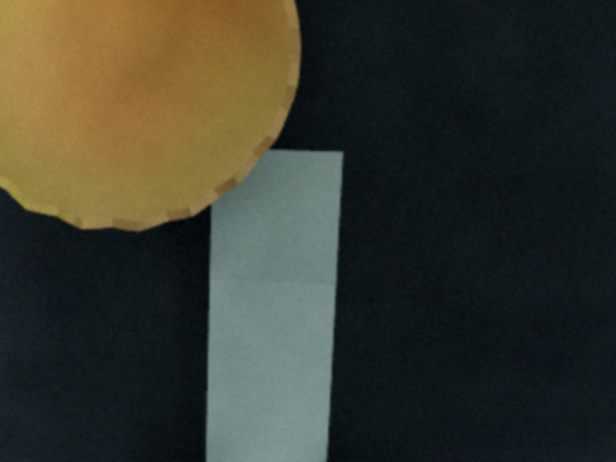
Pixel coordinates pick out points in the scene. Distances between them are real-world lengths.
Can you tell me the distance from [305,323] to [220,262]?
0.051 feet

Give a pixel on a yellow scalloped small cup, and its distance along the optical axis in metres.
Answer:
(164, 22), 0.181 metres

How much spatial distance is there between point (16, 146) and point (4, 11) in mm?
19

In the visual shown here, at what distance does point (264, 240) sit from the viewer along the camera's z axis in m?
0.188

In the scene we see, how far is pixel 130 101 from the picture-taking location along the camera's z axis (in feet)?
0.599

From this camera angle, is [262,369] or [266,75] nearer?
[266,75]

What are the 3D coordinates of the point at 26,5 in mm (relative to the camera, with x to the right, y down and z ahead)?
(-39, -31, 176)

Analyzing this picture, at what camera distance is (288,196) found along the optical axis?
0.609ft

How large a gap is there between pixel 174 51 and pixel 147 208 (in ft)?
0.084

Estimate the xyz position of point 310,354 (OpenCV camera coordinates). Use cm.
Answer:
(0.0, 1.8, 19.3)

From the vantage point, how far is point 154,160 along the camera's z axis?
0.178 m

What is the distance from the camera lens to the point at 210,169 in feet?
0.569

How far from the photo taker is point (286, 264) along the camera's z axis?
0.189m

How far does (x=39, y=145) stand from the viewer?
176mm

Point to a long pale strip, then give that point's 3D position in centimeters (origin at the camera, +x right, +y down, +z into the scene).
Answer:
(262,214), at (-0.7, -0.2, 18.7)

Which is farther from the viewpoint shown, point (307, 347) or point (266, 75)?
point (307, 347)

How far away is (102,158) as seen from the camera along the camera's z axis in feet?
0.585

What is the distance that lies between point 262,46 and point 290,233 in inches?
1.16
